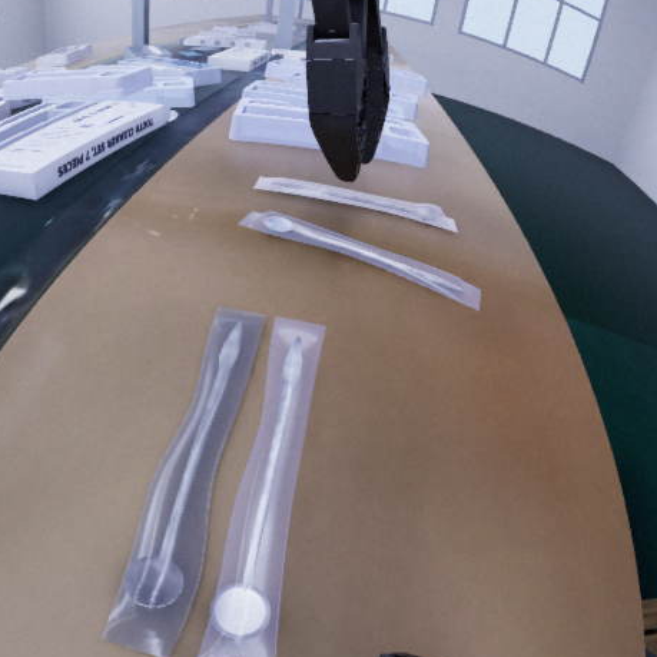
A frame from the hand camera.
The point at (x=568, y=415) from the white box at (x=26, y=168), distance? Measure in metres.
0.477

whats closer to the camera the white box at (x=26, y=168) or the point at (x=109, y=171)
white box at (x=26, y=168)

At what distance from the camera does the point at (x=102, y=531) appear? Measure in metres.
0.141

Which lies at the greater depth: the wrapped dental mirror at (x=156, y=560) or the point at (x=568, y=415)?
point at (x=568, y=415)

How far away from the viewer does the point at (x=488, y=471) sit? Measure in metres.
0.201

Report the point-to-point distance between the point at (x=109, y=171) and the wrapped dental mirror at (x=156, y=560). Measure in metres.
0.372

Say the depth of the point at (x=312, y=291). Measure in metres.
0.277

